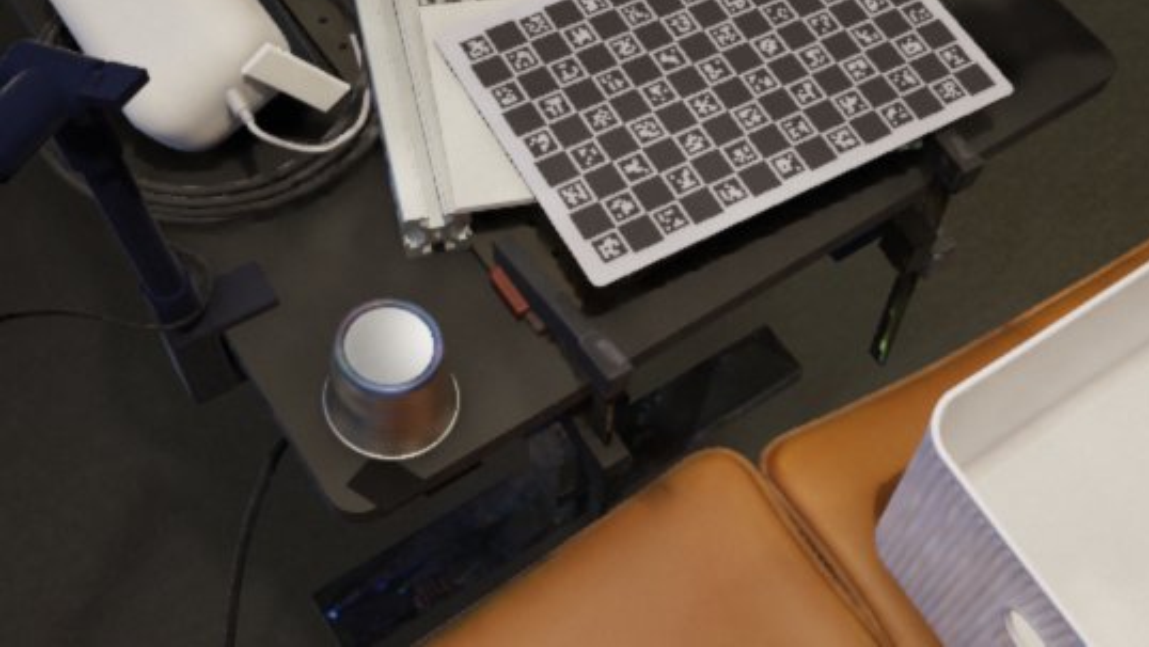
**Question:** Looking at the picture, what's the actual width of the metallic cup at (398, 355)?
**Answer:** 66 millimetres

**Question:** Compute the depth of the metallic cup at (398, 355) in camera coordinates.
**Answer:** 729 millimetres

